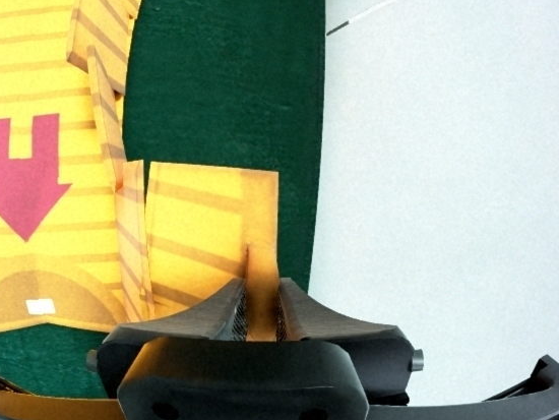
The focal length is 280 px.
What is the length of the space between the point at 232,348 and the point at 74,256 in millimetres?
217

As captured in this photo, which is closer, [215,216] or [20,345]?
[215,216]

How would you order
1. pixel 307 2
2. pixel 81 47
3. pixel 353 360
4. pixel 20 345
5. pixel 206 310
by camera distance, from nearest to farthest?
pixel 353 360 → pixel 206 310 → pixel 81 47 → pixel 20 345 → pixel 307 2

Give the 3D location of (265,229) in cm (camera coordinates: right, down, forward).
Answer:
(-0.5, 0.8, 11.1)

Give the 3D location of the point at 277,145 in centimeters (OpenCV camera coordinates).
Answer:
(-0.1, -5.7, 24.0)

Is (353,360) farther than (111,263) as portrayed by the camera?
No

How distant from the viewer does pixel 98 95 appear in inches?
4.03

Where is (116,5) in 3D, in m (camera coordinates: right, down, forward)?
(-0.112, -0.143, 0.131)

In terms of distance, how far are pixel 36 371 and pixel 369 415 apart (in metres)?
0.314

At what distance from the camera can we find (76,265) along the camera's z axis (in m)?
0.173

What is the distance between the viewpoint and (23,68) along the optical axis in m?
0.127

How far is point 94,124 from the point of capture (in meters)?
0.165

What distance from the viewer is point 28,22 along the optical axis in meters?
0.118

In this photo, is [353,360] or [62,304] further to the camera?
[62,304]

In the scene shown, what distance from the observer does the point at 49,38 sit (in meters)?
0.131

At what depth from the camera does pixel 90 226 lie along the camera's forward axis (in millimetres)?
175

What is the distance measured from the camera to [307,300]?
82 mm

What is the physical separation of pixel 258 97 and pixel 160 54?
0.092m

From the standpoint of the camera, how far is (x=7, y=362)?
0.477 ft

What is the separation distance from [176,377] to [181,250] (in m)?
0.111

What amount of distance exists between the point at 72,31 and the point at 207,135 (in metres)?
0.133

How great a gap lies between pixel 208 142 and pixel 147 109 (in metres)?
0.057

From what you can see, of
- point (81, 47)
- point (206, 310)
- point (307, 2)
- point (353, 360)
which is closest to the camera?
point (353, 360)
